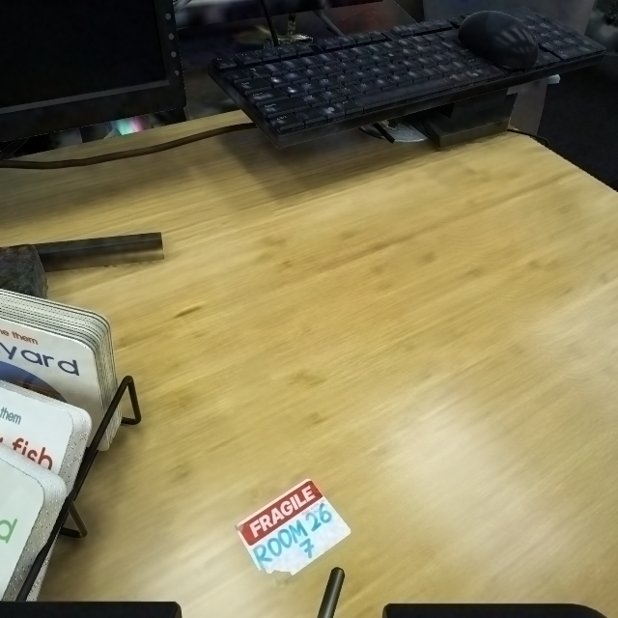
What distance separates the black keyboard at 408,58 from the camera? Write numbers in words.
five hundred thirty-four millimetres
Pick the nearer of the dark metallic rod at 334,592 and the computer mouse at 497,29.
the dark metallic rod
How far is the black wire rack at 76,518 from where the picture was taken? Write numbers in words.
two hundred fifty millimetres
